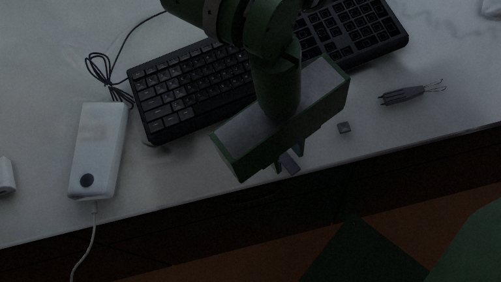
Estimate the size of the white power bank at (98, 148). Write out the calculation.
Actual size ≈ 15.0 cm
Edges: (90, 199), (107, 102)
Apparent size = sqrt((107 - 90)^2 + (199 - 102)^2) = 98 px
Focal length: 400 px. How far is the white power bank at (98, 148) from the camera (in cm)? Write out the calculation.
Distance from the camera = focal length * actual size / apparent size = 400 * 15.0 / 98 = 61.2 cm
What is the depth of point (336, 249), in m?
1.003
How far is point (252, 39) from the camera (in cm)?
28.1
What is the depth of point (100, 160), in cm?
58.7
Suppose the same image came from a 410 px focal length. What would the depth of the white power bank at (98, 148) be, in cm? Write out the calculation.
Distance from the camera = focal length * actual size / apparent size = 410 * 15.0 / 98 = 62.8 cm
